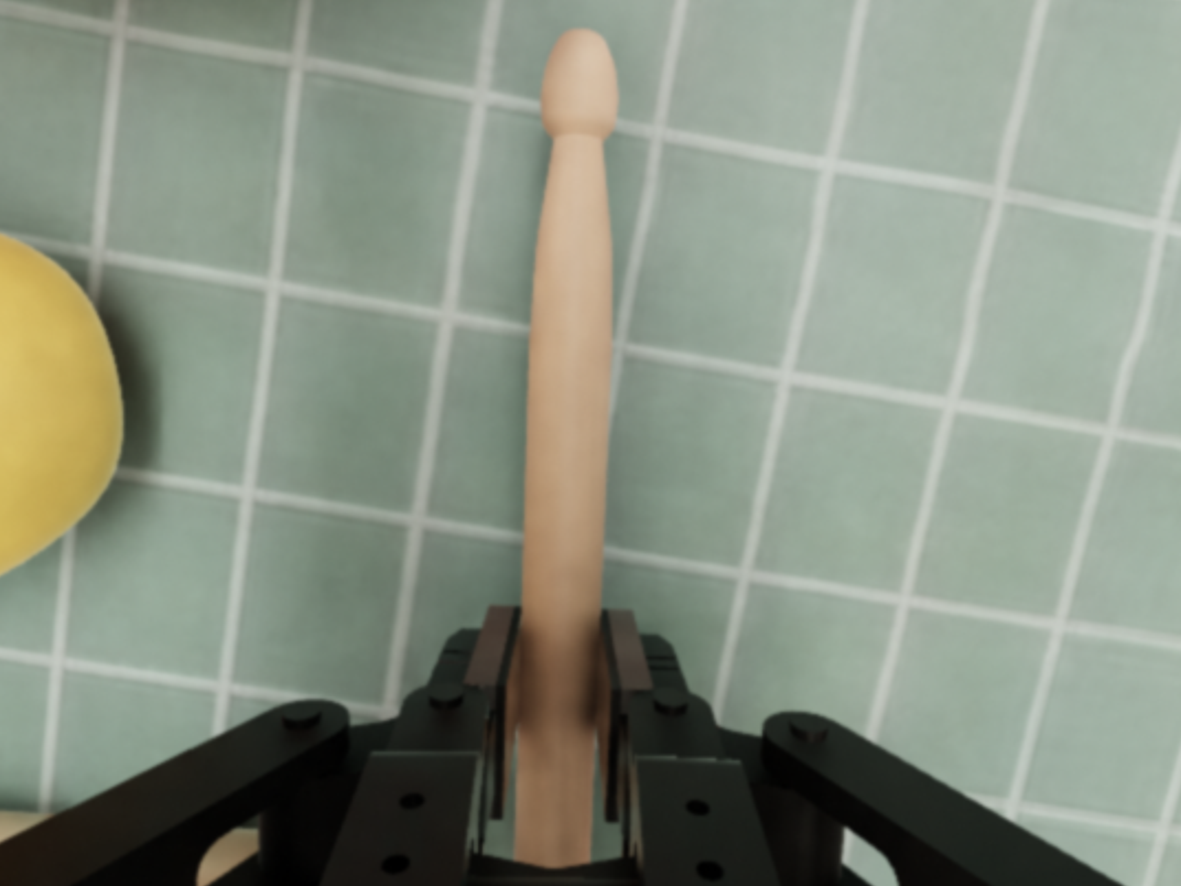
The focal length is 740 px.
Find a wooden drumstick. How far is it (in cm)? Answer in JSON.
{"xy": [569, 342], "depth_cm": 13.0}
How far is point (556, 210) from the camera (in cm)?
13.0
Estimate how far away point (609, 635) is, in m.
0.133
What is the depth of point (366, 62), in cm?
16.0
